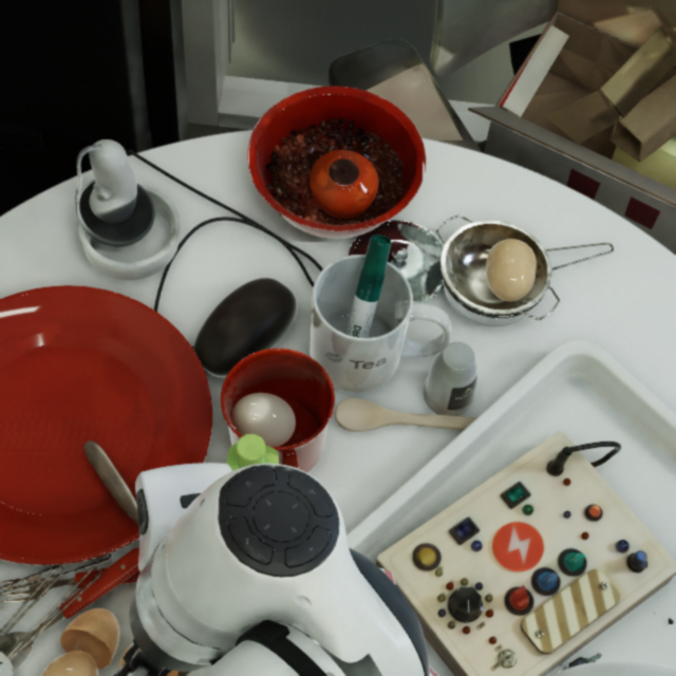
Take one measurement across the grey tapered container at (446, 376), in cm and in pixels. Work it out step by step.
True span: about 4.2 cm
Edge pixels: (427, 376), (476, 381)
Apparent span = sqrt((476 - 427)^2 + (381 - 376)^2) = 49 px
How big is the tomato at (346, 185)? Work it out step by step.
True span: about 6.3 cm
Edge pixels: (319, 158), (367, 206)
Apparent span = sqrt((367 - 319)^2 + (206 - 158)^2) = 68 px
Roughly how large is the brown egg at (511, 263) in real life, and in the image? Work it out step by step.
True span: about 5.8 cm
Edge pixels: (511, 238), (511, 301)
Apparent span = 301 - 238 = 63 px
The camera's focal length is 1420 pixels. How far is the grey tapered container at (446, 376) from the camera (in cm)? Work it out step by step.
Distance from the camera = focal length * true span / apparent span = 1420 * 4.2 / 49 = 121.7 cm
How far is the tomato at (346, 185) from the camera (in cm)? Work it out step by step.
Distance from the camera = focal length * true span / apparent span = 1420 * 6.3 / 68 = 131.6 cm
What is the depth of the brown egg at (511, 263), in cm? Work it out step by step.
Distance from the camera = focal length * true span / apparent span = 1420 * 5.8 / 63 = 130.7 cm
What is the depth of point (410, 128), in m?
1.310
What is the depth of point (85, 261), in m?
1.286
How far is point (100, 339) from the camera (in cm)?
123.7
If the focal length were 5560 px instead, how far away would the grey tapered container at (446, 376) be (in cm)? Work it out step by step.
Distance from the camera = focal length * true span / apparent span = 5560 * 4.2 / 49 = 476.6 cm
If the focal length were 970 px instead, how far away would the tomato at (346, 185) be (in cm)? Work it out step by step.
Distance from the camera = focal length * true span / apparent span = 970 * 6.3 / 68 = 89.9 cm
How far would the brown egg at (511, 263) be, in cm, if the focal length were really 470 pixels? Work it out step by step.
Distance from the camera = focal length * true span / apparent span = 470 * 5.8 / 63 = 43.3 cm
